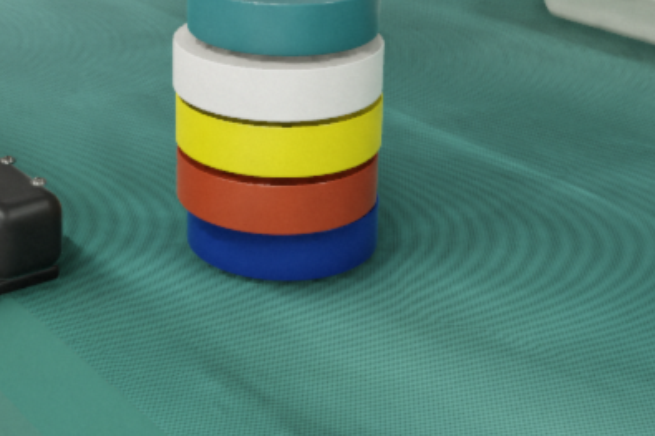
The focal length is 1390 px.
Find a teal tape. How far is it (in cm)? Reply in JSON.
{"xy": [279, 7], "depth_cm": 47.3}
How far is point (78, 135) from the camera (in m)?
0.642
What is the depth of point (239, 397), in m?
0.431
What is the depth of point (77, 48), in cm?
76.8
